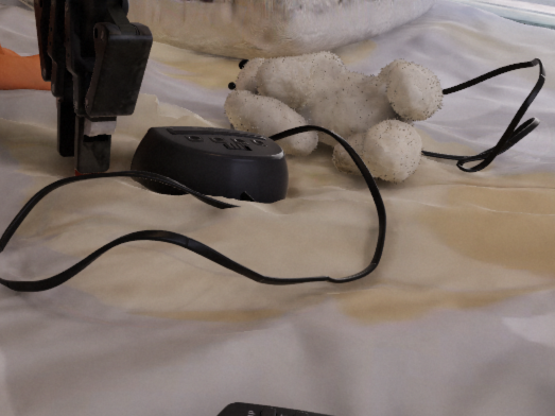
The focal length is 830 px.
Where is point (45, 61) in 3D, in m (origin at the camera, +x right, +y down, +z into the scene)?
(-0.153, -0.097, 0.540)

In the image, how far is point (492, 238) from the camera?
0.501 m

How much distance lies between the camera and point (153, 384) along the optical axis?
288mm

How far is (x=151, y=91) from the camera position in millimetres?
770

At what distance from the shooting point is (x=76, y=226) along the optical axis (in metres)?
0.445

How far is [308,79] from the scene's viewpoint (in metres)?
0.621

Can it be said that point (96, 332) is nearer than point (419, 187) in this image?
Yes

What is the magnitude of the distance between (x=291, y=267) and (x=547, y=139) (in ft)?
1.420

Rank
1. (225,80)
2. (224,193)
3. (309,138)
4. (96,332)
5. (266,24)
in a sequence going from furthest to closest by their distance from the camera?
(266,24) > (225,80) > (309,138) > (224,193) > (96,332)

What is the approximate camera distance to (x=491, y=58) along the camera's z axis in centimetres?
114.2

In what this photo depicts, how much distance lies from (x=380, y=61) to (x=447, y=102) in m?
0.207

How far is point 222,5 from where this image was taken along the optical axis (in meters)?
0.957

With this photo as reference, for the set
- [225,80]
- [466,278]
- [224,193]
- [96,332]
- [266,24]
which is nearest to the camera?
[96,332]

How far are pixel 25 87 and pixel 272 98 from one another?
0.195 metres

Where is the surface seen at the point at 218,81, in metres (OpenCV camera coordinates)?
(-0.062, -0.132, 0.864)

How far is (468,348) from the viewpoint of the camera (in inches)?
14.57

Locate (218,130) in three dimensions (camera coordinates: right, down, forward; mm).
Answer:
(-39, -51, 547)

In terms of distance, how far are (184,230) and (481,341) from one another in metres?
0.177

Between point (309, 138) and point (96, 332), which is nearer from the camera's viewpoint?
point (96, 332)

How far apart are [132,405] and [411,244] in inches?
9.79

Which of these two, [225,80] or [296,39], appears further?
[296,39]

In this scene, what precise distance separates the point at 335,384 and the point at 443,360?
5.9 cm

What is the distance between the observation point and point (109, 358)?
0.315 metres
